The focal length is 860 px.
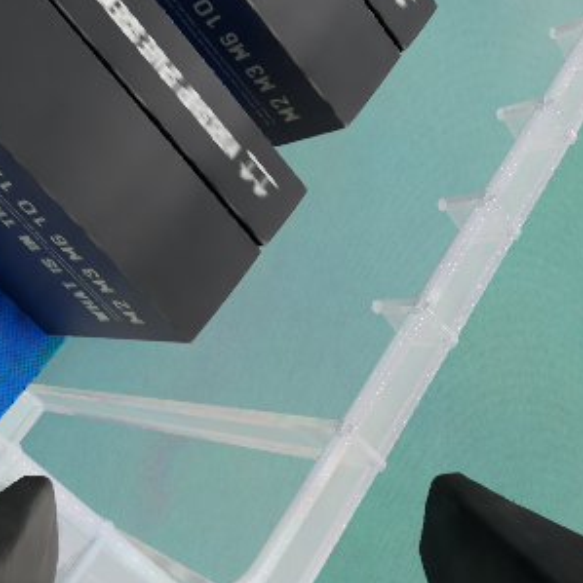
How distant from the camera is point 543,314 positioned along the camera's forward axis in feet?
1.516

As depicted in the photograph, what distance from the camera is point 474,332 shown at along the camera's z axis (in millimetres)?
430

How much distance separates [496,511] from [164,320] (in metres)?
0.123

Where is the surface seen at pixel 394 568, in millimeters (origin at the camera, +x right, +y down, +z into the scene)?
(45, 123, 396)

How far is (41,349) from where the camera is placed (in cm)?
26.6

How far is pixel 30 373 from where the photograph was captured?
0.265 metres

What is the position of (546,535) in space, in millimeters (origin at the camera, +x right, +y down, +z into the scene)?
(22, 21, 78)

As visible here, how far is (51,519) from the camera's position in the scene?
0.087 m

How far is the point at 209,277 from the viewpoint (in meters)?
0.201

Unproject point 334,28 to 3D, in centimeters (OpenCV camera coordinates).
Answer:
(1.1, -6.9, 22.6)

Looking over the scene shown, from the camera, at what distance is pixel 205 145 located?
0.661ft

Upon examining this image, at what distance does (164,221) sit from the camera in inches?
7.64

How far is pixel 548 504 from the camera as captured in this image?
1.520 feet
